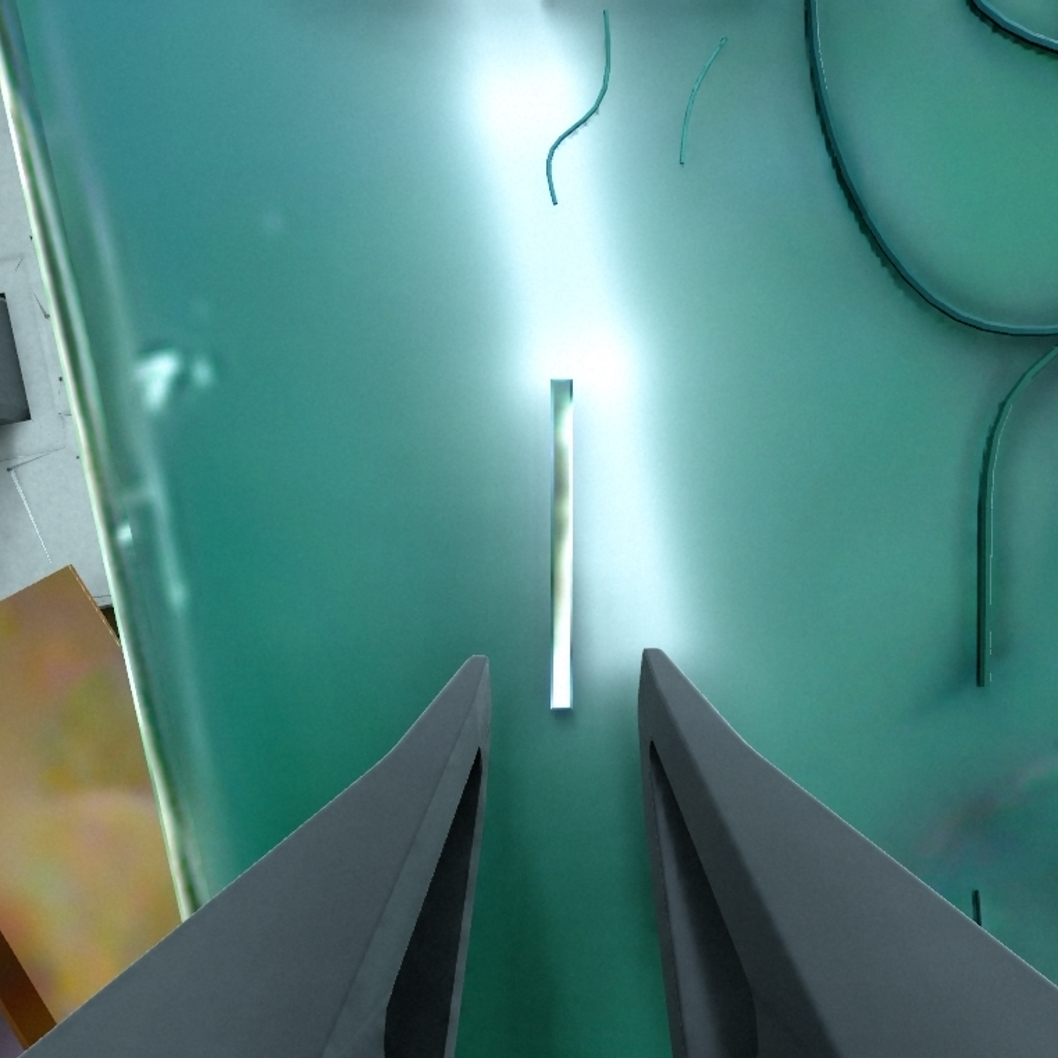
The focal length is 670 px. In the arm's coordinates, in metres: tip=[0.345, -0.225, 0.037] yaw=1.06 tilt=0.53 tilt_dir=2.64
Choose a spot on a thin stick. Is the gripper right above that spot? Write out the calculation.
Thin stick: at (559, 388)
Spot straight below the gripper: (563, 636)
Gap right in the picture ~ -0.002 m
Gap up in the picture ~ 0.057 m
Picture right, in the arm's axes = (cos(yaw), sin(yaw)) = (cos(1.06), sin(1.06)) = (0.489, 0.872)
Picture up, in the arm's axes = (-sin(yaw), cos(yaw)) = (-0.872, 0.489)
Move = gap right * picture right + gap up * picture up = -0.002 * (0.489, 0.872) + 0.057 * (-0.872, 0.489) = (-0.051, 0.026) m
Target = tip + move = (0.345, -0.225) + (-0.051, 0.026) = (0.294, -0.199) m
Length of the move = sqrt((-0.051)**2 + 0.026**2) = 0.057 m
Lined up (within 0.02 m)? 0.057 >= 0.02, so no
